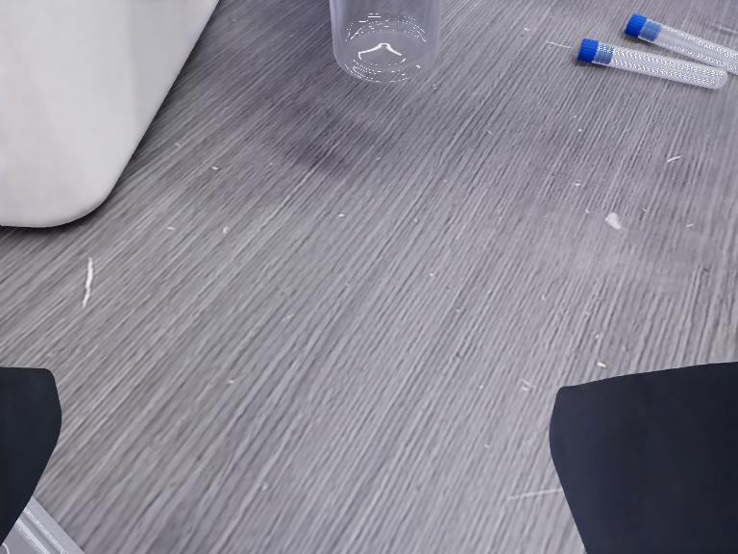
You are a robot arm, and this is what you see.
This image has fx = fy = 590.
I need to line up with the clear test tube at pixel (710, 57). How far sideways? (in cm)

right by 22.2

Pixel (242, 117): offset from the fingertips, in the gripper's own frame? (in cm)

left by 5.9 / down by 3.2 / forward by 25.0

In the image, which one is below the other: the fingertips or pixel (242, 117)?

the fingertips

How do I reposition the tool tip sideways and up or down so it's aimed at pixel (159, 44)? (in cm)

left by 9.5 / up by 0.6

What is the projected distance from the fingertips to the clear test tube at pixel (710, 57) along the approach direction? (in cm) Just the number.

31.5

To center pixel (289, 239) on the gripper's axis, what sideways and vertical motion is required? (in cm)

left by 2.6 / down by 6.6

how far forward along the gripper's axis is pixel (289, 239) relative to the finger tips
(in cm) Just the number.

17.2

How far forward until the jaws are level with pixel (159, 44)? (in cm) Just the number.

24.4

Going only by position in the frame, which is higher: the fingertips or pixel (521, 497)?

the fingertips

